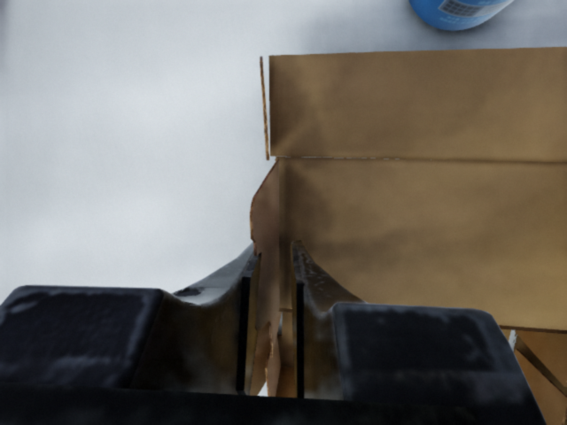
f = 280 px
the point at (344, 134) distance from viewpoint = 5.7in.
distance from camera to the point at (81, 97) = 8.2in.
3D distance between the point at (344, 134) and the point at (326, 155) = 0.6in.
camera range to the point at (370, 58) = 5.1in.
camera distance the point at (134, 281) minus the point at (326, 155) = 3.5in.
the point at (55, 175) observed depth = 8.9in.
the point at (196, 198) z distance from camera = 8.5in.
distance between the point at (196, 198) and the point at (81, 97) = 4.4in.
